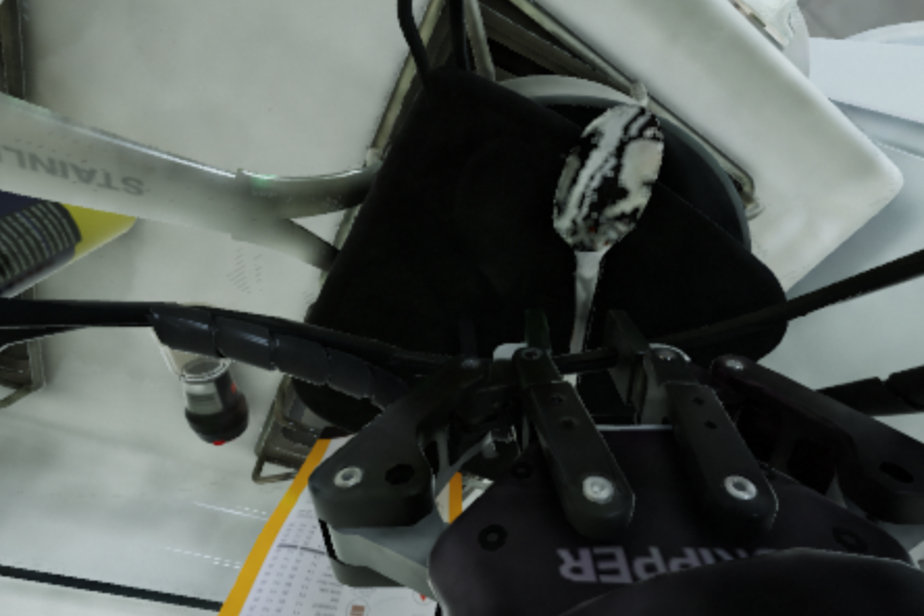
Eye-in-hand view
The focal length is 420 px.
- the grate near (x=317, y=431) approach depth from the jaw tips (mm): 128
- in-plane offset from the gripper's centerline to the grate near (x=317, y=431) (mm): 182 left, 147 down
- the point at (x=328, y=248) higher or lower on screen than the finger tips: higher
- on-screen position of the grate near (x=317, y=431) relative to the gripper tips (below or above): below
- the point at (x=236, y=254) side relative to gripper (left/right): left
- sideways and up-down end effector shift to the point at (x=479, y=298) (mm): 38 left, 12 up
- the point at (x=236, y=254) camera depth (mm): 289
